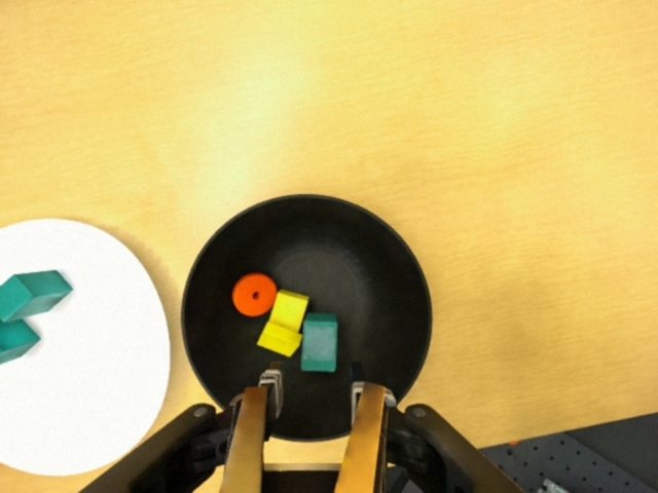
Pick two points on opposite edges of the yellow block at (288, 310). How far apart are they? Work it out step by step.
Actual span ≈ 2.8 cm
Endpoints: (273, 305), (304, 315)
Span in pixels = sqrt((304 - 273)^2 + (315 - 305)^2) = 33 px
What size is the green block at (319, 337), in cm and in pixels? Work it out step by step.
Actual span ≈ 4.6 cm
Endpoints: (318, 370), (320, 313)
Span in pixels = sqrt((320 - 318)^2 + (370 - 313)^2) = 57 px
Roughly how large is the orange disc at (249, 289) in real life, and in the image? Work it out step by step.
Actual span ≈ 3.7 cm
Endpoints: (239, 279), (269, 309)
Span in pixels = sqrt((269 - 239)^2 + (309 - 279)^2) = 42 px
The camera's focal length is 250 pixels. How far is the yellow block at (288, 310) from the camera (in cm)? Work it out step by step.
Depth = focal length * actual span / span in pixels = 250 * 2.8 / 33 = 21.2 cm
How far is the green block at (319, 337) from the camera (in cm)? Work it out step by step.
Depth = focal length * actual span / span in pixels = 250 * 4.6 / 57 = 20.2 cm
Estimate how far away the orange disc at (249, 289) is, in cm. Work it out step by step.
Depth = focal length * actual span / span in pixels = 250 * 3.7 / 42 = 22.0 cm
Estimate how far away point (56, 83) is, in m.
0.228
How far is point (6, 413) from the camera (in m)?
0.228
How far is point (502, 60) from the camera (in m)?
0.228
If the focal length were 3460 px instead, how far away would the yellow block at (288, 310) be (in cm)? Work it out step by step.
Depth = focal length * actual span / span in pixels = 3460 * 2.8 / 33 = 293.6 cm
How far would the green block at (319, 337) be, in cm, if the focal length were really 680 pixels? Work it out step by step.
Depth = focal length * actual span / span in pixels = 680 * 4.6 / 57 = 54.9 cm
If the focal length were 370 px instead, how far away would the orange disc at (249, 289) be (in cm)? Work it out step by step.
Depth = focal length * actual span / span in pixels = 370 * 3.7 / 42 = 32.6 cm
